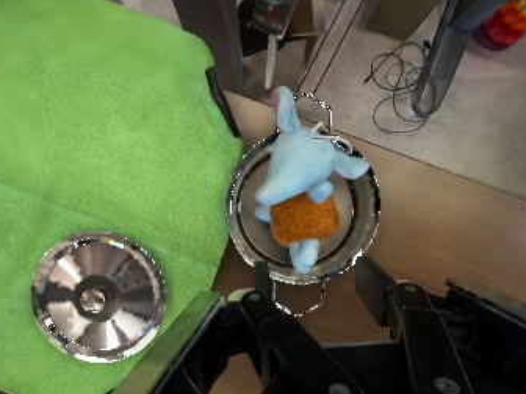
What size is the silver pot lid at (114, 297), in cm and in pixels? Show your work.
Real size ≈ 9.8 cm
Edges: (29, 297), (165, 297)
Size in pixels = 165 - 29 = 136 px
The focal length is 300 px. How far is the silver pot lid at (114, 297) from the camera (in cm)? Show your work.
Depth = focal length * real size / size in pixels = 300 * 9.8 / 136 = 21.6 cm
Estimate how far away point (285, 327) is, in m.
0.10
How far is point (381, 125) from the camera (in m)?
0.90
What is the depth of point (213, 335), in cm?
11.5
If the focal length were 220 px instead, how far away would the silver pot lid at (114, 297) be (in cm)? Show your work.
Depth = focal length * real size / size in pixels = 220 * 9.8 / 136 = 15.9 cm
